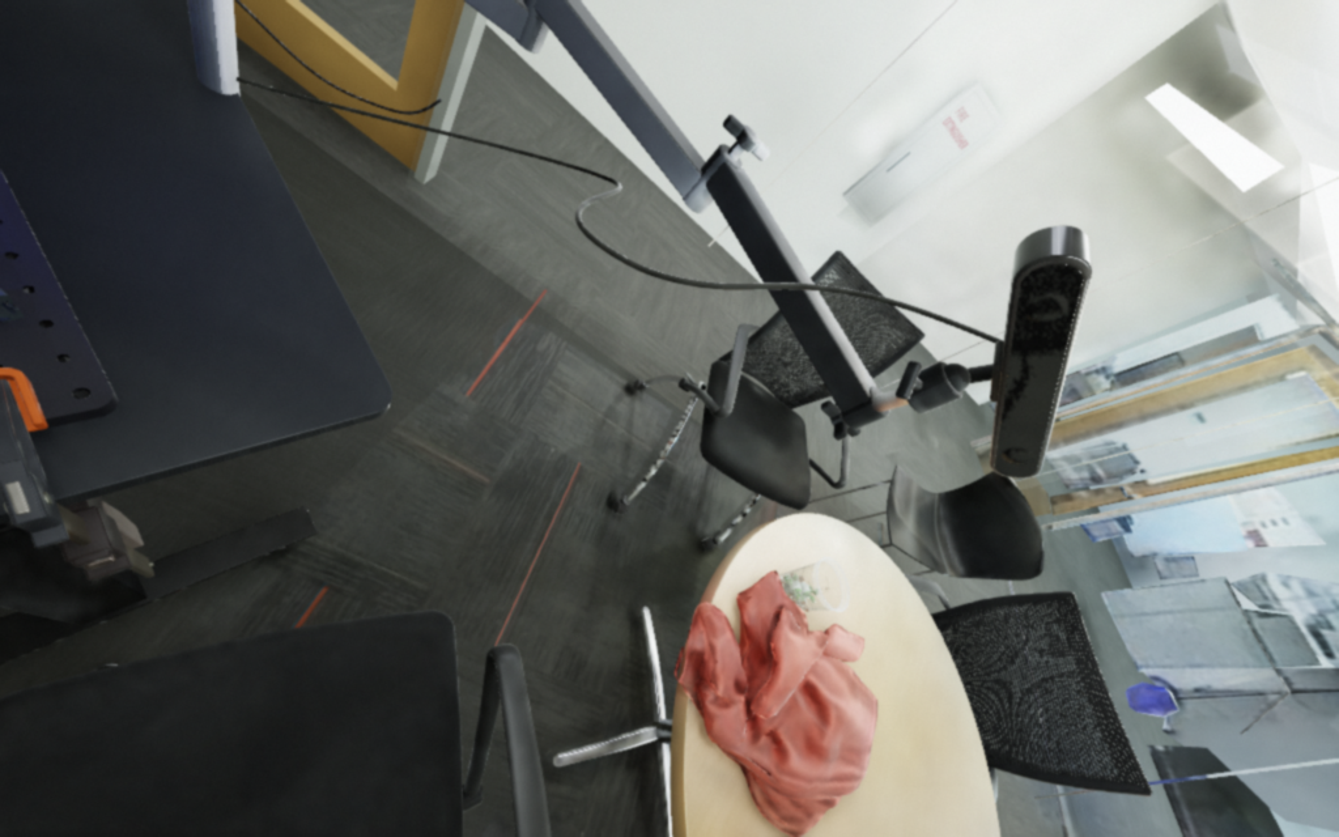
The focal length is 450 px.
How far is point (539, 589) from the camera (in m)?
1.324
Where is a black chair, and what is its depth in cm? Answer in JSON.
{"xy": [1074, 627], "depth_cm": 129.1}
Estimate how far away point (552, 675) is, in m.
1.252
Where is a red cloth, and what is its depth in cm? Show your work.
Position in the image: (815, 756)
Opposite edges: (740, 620), (855, 789)
Size in the image = √((855 - 740)² + (789 - 620)²) = 204 px
True size ≈ 33.1 cm
Depth = focal length · true size / size in the image = 450 · 33.1 / 204 = 73.0 cm
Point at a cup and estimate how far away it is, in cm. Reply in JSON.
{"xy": [832, 587], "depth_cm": 84.2}
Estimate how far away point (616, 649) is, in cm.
139.5
